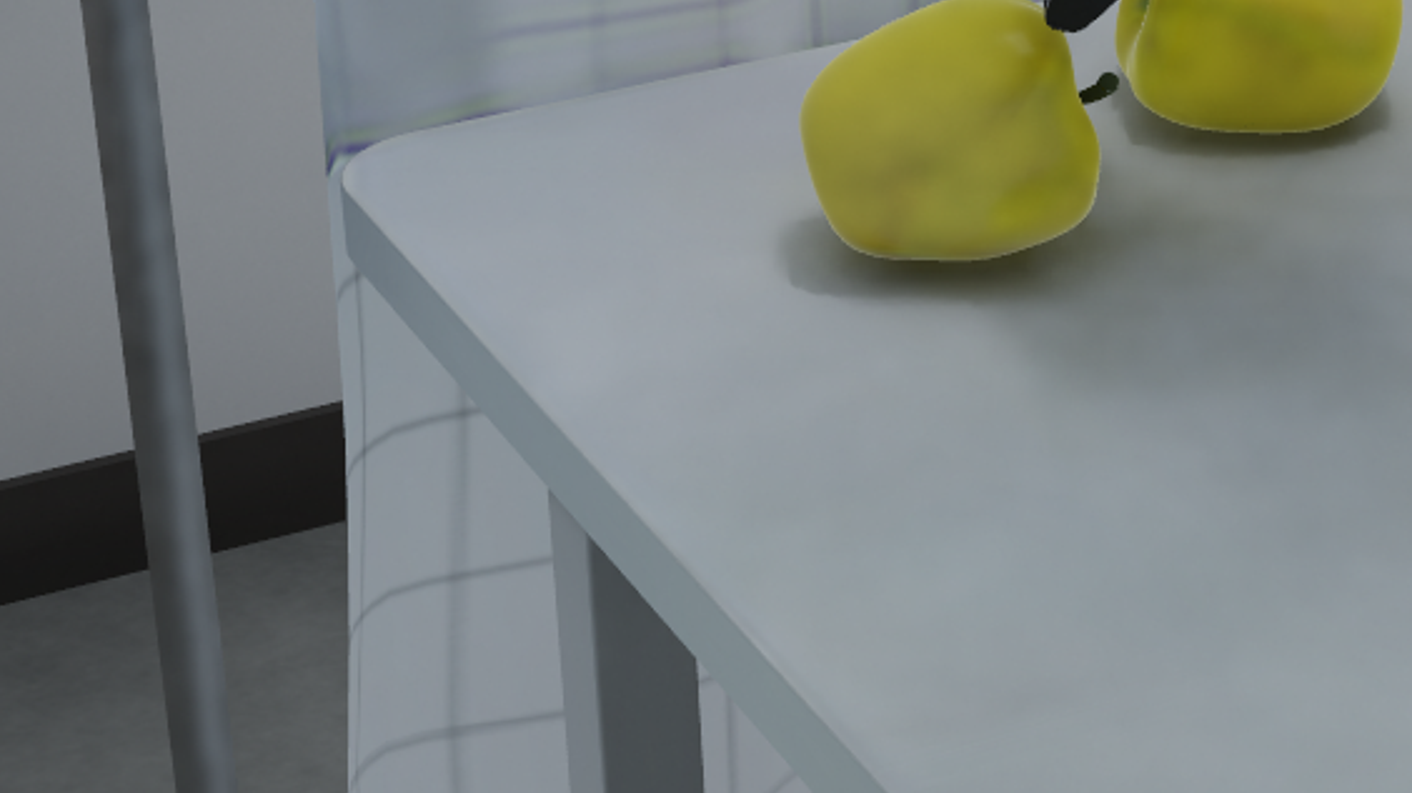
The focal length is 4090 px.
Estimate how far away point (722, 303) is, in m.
1.206
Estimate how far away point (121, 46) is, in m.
1.342
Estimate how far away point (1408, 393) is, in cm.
114.4
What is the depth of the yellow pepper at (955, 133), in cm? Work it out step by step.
Physical size ~ 9.9 cm
Edge pixels: (811, 182), (1118, 79)
Apparent size = sqrt((1118 - 811)**2 + (182 - 79)**2) = 324 px
Depth = focal length * physical size / apparent size = 4090 * 9.9 / 324 = 125.0 cm
